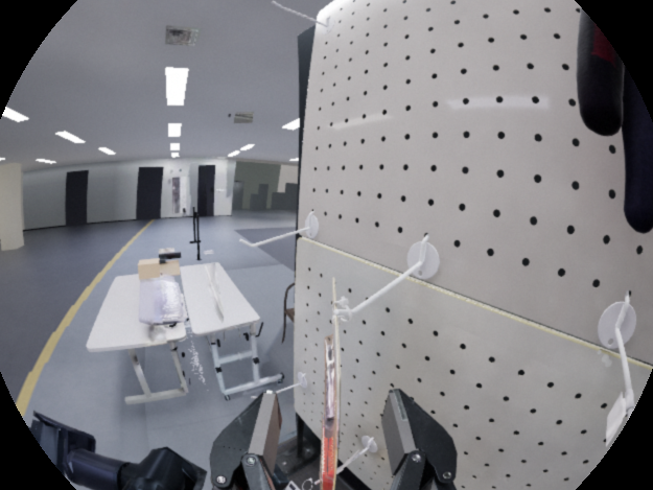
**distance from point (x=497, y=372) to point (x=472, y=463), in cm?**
12.1 cm.

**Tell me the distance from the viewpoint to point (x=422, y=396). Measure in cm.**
19.8 cm.

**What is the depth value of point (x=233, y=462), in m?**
0.061 m.

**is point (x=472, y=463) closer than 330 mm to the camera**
Yes.

